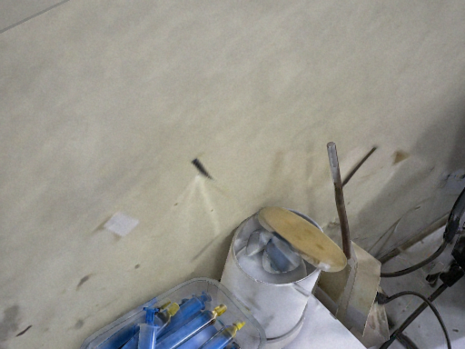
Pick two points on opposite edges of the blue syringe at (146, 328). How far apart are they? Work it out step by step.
True span ≈ 1.9 cm
Opposite edges: (139, 328), (159, 328)
Span in the image = 159 - 139 = 20 px
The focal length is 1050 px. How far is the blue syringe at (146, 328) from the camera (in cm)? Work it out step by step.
Depth = focal length · true span / span in the image = 1050 · 1.9 / 20 = 99.8 cm
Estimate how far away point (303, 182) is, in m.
1.06
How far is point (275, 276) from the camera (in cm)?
103.9
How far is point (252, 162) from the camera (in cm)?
96.5
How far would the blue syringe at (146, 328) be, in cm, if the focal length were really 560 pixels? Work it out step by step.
Depth = focal length · true span / span in the image = 560 · 1.9 / 20 = 53.2 cm
